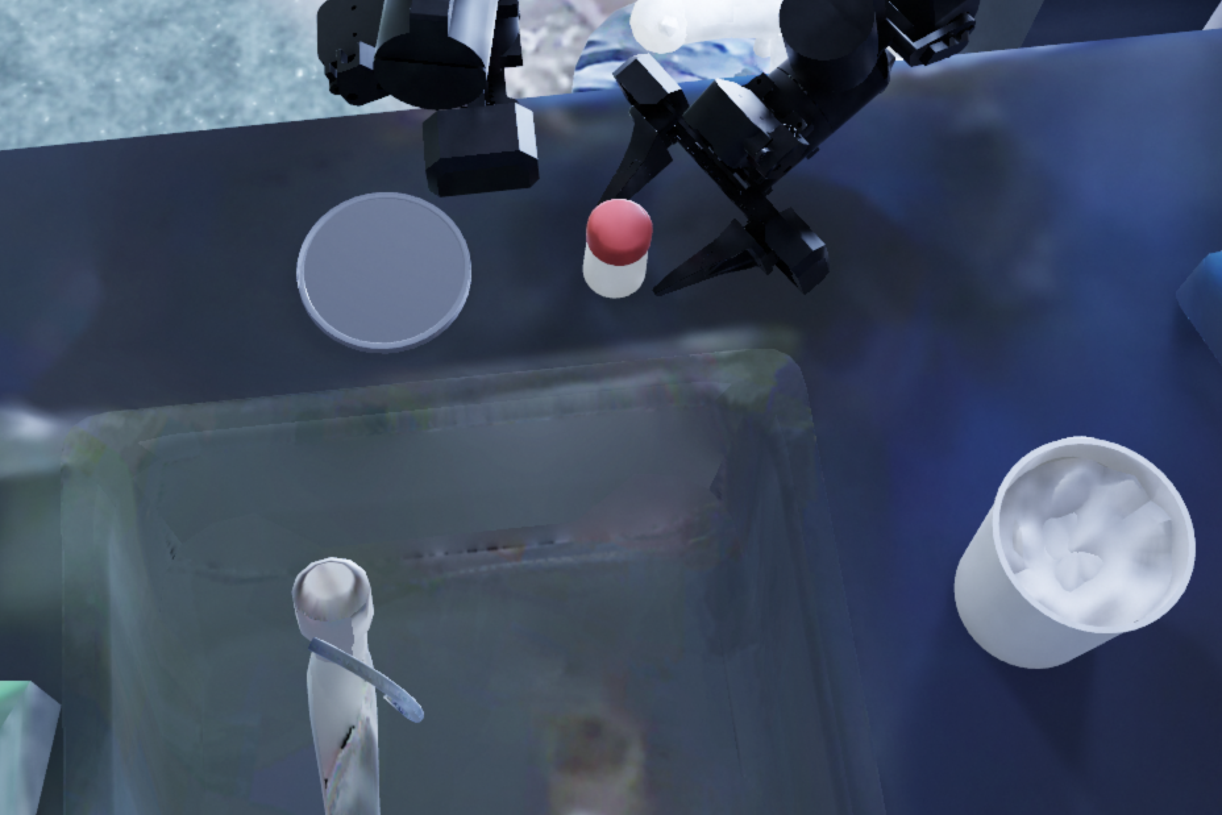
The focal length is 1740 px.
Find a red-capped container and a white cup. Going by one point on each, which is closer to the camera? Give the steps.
Red-capped container: at (618, 219), depth ≈ 110.3 cm
White cup: at (1050, 535), depth ≈ 99.5 cm
Compare the depths: 99.5 < 110.3
Closer: white cup
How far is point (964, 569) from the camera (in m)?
1.052
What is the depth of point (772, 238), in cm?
109.7
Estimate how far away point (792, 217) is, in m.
1.101
